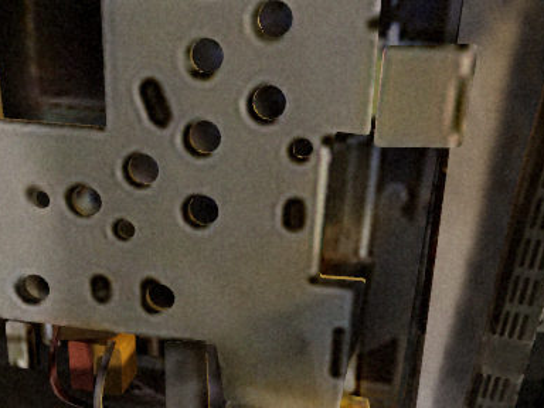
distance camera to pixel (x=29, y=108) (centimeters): 8.3
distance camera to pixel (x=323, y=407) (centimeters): 8.0
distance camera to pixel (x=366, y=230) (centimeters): 7.9
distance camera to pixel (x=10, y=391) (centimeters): 11.2
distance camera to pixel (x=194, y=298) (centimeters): 7.8
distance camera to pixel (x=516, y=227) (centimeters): 13.7
